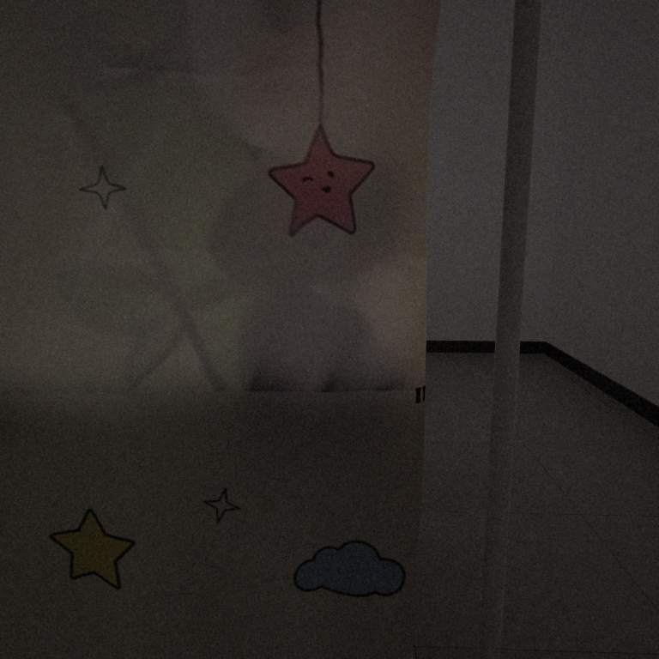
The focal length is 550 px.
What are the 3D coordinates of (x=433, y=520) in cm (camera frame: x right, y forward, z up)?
(32.9, 174.7, -60.3)

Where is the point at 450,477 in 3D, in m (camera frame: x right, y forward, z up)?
(0.447, 2.049, -0.549)

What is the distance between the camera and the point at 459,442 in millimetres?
2389

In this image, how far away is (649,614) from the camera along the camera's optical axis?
4.331 ft

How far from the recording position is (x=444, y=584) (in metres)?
1.43

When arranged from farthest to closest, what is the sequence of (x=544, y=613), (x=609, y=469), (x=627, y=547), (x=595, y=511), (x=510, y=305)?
(x=609, y=469)
(x=595, y=511)
(x=627, y=547)
(x=544, y=613)
(x=510, y=305)

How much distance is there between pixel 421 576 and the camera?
1465 mm

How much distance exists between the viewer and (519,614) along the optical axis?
4.327 ft

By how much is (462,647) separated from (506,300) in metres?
1.03

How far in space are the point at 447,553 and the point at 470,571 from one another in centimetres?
9.5

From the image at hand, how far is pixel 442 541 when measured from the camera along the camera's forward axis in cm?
162.7

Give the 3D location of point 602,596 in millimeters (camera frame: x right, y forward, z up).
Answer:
(684, 1384, -669)

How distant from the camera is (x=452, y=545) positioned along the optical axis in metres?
1.61

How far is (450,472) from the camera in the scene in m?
2.09

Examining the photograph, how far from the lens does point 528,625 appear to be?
1.28 metres

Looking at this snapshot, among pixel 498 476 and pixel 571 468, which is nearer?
pixel 498 476

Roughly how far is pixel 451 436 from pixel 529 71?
7.044 ft

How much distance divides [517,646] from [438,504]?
0.64m

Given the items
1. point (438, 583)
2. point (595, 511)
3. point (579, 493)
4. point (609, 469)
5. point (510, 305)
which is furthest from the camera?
point (609, 469)

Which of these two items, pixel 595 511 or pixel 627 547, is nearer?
pixel 627 547

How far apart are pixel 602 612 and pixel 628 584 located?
15.7 centimetres

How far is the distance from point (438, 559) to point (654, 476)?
1049 mm

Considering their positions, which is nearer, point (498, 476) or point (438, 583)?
point (498, 476)
